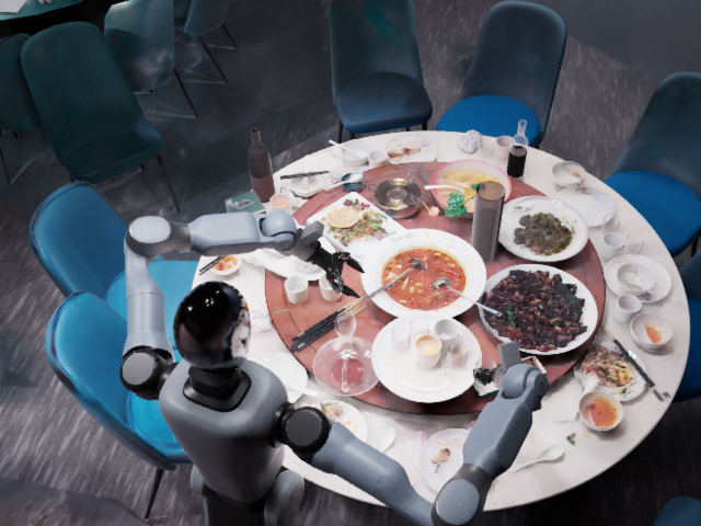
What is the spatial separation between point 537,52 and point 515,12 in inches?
8.16

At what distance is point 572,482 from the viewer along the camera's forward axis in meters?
2.094

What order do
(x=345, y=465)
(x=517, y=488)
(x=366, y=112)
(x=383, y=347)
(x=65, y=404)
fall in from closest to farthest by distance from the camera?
(x=345, y=465) → (x=517, y=488) → (x=383, y=347) → (x=65, y=404) → (x=366, y=112)

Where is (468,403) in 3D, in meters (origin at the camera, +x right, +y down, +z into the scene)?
(0.331, 0.395, 2.219)

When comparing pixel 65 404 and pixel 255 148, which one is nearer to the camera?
pixel 255 148

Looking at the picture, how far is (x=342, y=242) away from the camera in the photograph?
2.614 meters

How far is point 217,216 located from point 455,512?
0.964 m

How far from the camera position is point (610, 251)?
2592 millimetres

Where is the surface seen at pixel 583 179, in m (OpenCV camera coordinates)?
(0.835, -0.300, 2.834)

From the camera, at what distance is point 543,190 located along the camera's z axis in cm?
287.7

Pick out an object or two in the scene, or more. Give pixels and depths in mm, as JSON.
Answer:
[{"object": "white cup", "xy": [300, 296], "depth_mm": 2454}, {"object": "chair", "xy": [369, 79], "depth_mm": 3953}]

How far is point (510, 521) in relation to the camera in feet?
9.274

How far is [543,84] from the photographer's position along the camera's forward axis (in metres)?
3.642

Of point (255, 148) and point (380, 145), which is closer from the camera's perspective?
point (255, 148)

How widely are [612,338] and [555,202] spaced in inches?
21.13

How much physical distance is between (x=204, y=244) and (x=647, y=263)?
1.475 metres

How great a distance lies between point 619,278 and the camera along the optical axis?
2.533m

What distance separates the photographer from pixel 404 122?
148.03 inches
